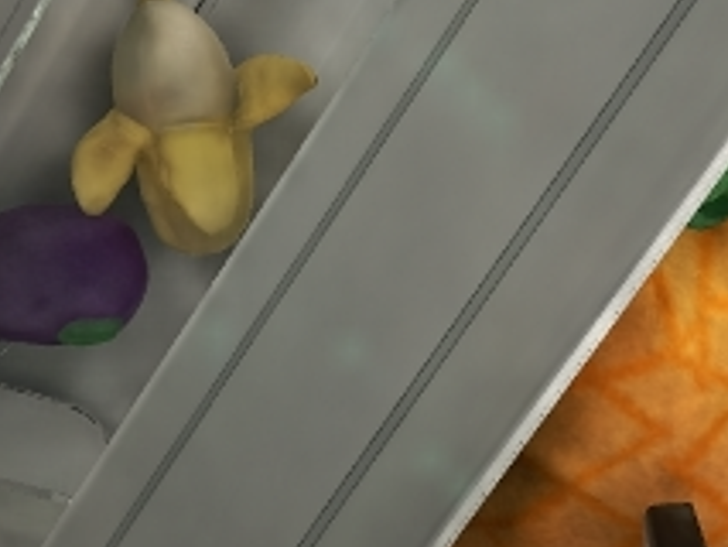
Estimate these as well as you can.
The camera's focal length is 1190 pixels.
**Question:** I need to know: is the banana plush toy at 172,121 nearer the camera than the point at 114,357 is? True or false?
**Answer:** true

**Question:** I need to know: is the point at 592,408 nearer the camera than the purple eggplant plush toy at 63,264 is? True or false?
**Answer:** true

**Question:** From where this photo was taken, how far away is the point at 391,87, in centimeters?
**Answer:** 21.3

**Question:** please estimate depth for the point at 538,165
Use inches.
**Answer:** 6.8

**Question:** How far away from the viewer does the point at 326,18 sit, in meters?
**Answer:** 0.568

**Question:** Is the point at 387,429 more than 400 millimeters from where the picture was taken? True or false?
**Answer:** false

